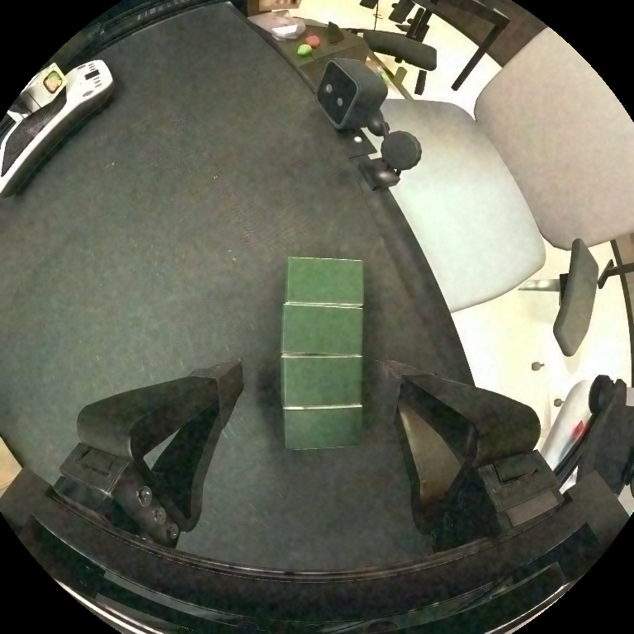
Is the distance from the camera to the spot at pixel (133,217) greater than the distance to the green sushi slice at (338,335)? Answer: Yes.
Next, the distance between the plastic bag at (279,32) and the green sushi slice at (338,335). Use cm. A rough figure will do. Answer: 77
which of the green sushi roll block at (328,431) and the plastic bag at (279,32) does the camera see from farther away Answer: plastic bag
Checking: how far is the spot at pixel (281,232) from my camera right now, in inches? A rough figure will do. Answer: 6
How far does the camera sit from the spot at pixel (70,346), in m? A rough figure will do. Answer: 0.13
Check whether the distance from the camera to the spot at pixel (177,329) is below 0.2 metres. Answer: Yes.
